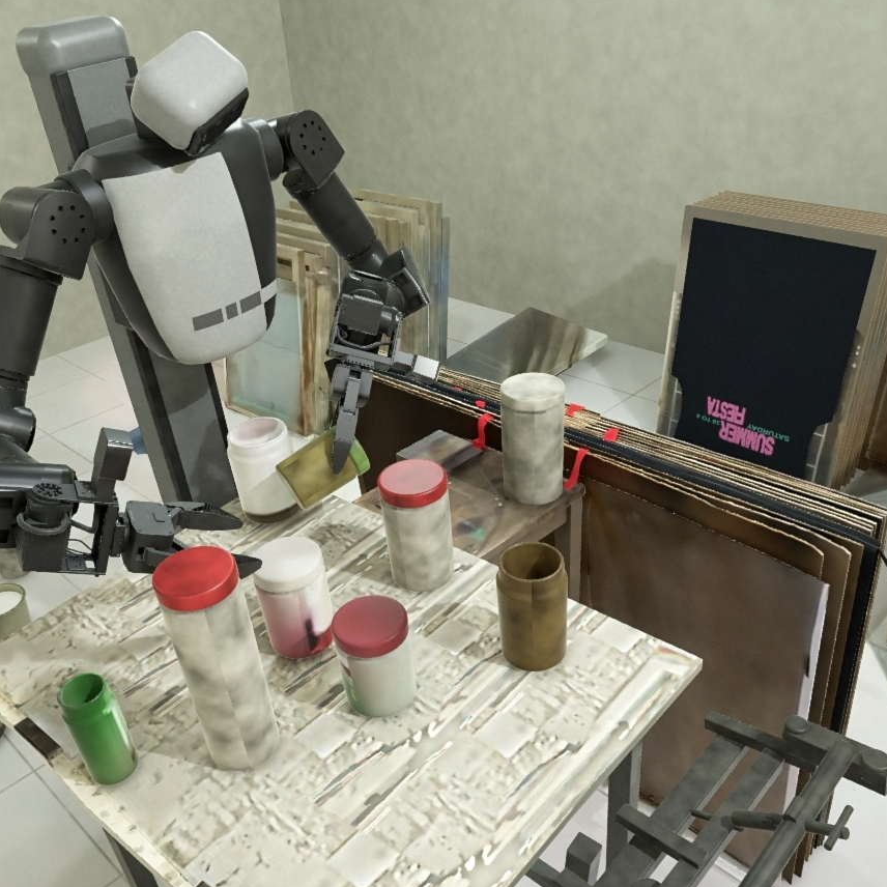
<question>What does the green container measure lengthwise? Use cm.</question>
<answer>about 13.9cm</answer>
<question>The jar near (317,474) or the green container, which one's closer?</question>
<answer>the green container</answer>
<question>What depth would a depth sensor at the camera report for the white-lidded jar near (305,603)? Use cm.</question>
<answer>about 114.7cm</answer>
